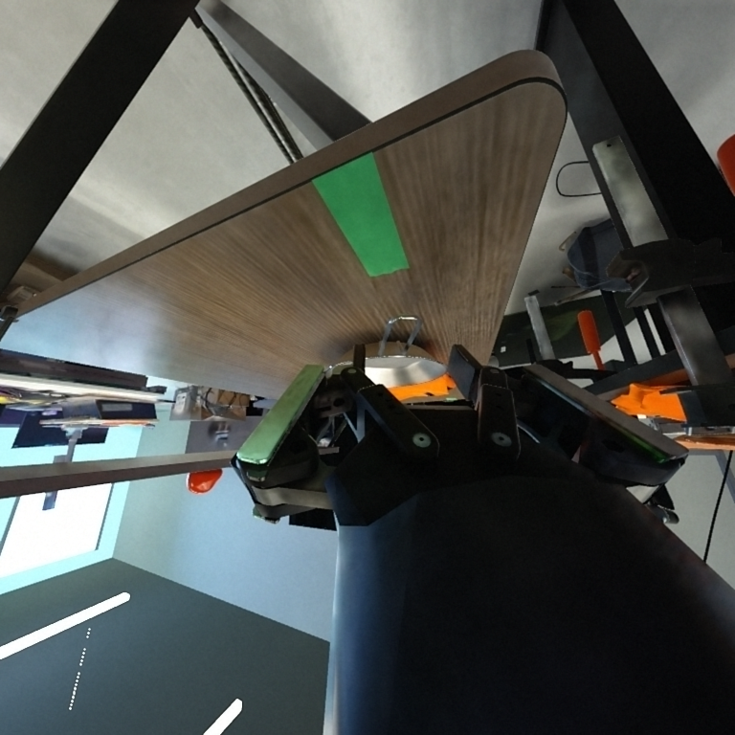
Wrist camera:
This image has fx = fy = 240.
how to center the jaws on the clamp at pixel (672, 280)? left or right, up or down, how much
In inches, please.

right: 7.5 / up: 1.9

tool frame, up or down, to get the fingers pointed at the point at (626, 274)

up

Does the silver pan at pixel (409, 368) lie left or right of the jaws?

right

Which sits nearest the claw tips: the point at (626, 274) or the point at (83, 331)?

point at (626, 274)

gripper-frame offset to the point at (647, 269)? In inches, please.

right: 7.1 / up: 2.1 / forward: 1.2

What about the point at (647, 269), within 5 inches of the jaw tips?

No.

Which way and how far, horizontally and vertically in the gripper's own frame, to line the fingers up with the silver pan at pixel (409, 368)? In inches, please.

right: 1.1 / down: 2.9

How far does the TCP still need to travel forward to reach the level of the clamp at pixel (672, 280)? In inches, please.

0.7

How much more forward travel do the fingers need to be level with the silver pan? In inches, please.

4.5

